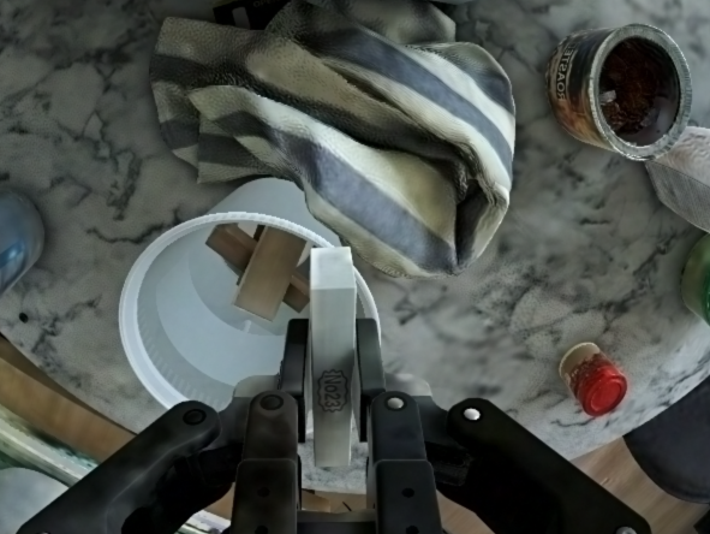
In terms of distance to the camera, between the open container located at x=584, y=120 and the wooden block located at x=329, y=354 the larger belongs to the open container.
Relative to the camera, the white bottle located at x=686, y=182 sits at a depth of 0.267 metres.
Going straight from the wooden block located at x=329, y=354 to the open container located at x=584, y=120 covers 0.226 metres.
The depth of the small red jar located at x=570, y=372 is 0.366 metres.
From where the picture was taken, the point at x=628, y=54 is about 0.263 metres away.
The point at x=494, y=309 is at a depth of 0.358 metres.
